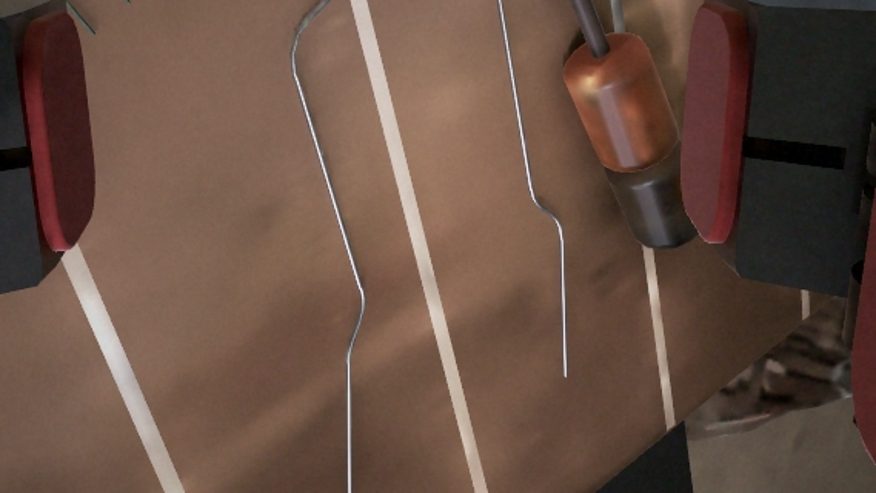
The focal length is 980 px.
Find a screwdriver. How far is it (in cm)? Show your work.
Position in the image: (605, 77)
Endpoints: (575, 107), (658, 74)
Span in the image = √((658 - 575)² + (107 - 74)²) = 89 px
Actual span ≈ 2.7 cm
Depth = focal length × actual span / span in the image = 980 × 2.7 / 89 = 29.7 cm
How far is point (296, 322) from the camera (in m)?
0.27
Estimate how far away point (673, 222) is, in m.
0.32
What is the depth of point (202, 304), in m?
0.25
